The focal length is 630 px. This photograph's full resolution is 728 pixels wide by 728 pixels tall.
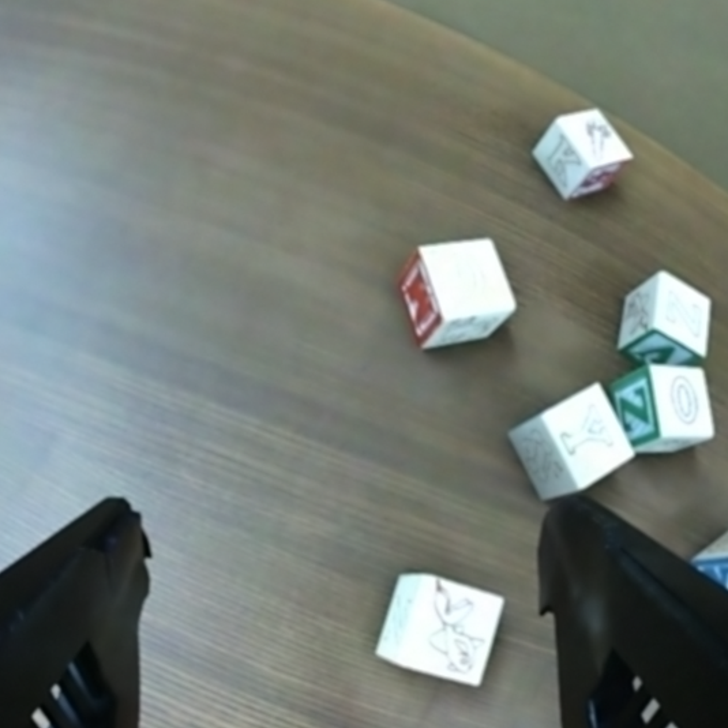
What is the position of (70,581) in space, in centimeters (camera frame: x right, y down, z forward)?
(-3.3, 2.4, 6.1)

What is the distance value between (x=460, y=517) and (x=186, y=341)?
12.1 centimetres

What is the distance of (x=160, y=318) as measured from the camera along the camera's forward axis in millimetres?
227

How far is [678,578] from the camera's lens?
6.3 centimetres

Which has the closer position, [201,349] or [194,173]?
[201,349]

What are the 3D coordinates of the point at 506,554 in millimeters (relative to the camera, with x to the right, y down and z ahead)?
(54, 71, 225)

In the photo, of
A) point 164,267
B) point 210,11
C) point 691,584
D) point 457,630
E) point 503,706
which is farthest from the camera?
point 210,11

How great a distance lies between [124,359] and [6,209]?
8.9 centimetres

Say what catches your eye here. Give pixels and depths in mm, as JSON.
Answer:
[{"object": "white cube", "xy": [454, 276], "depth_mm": 224}]

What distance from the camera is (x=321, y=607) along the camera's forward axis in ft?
0.671

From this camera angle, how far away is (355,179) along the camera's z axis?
0.267m

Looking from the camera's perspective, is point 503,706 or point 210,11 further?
point 210,11

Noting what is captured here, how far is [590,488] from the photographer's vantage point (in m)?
0.242

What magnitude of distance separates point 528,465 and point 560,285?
8.7 centimetres

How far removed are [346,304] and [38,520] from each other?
5.53 inches

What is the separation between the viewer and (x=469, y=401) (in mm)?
243

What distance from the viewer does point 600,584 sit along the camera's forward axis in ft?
0.236

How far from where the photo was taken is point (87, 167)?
0.794ft
